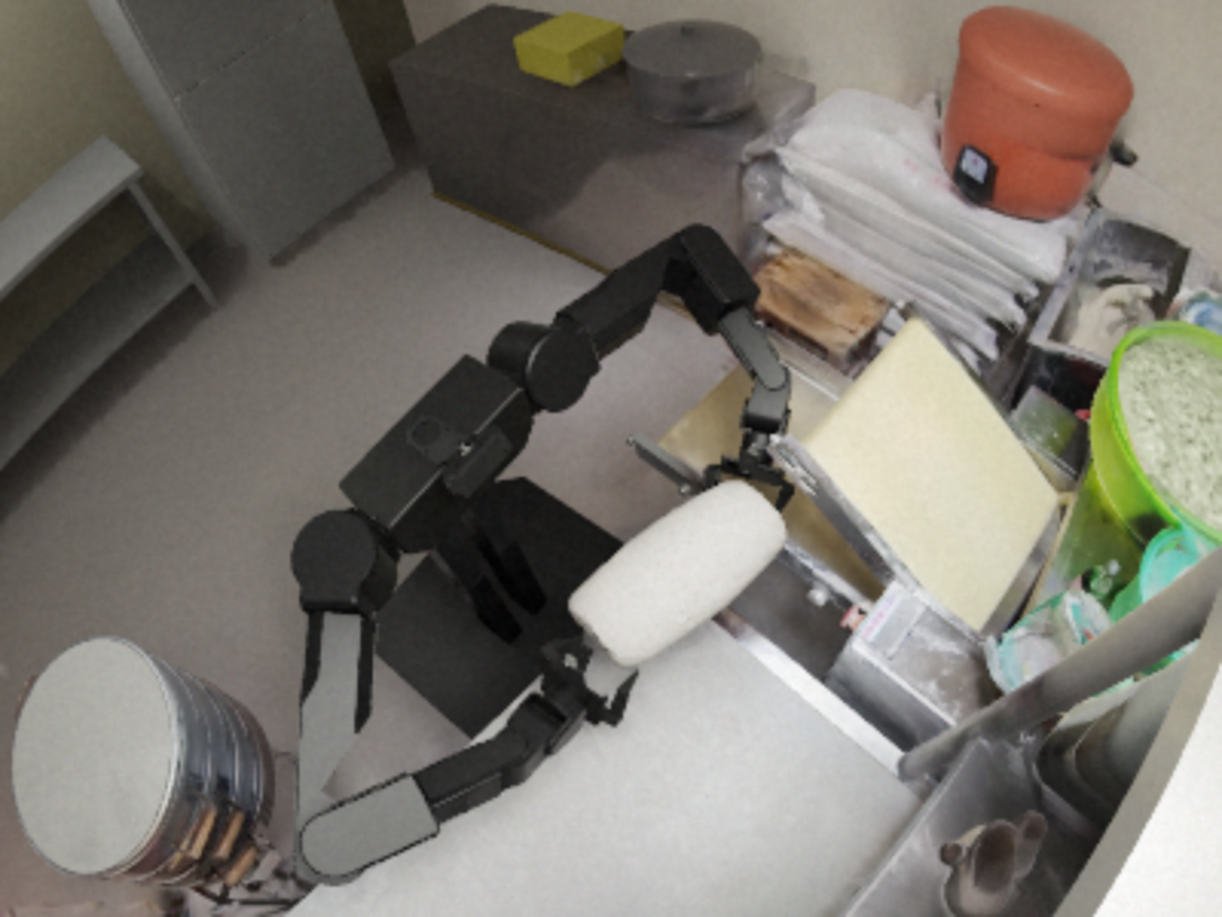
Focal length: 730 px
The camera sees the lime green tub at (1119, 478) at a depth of 87.4 centimeters.
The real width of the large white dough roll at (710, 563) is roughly 16.2 centimeters.
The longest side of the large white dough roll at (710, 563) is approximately 32.8 centimeters.
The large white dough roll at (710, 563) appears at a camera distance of 102.8 centimeters.
